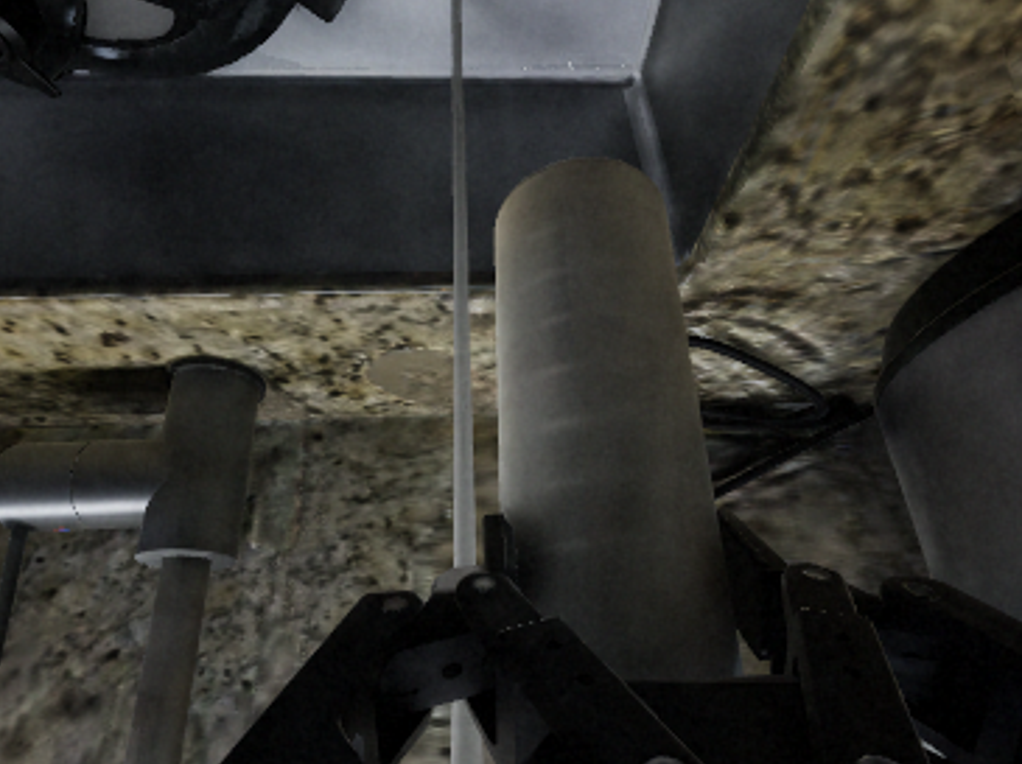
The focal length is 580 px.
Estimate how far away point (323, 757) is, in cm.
7.6
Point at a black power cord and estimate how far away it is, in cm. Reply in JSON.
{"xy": [835, 412], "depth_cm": 37.6}
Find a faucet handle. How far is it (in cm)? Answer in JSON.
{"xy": [23, 491], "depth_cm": 28.3}
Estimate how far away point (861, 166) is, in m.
0.220
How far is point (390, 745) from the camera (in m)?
0.107
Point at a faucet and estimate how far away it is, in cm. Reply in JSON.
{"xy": [189, 505], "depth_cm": 28.1}
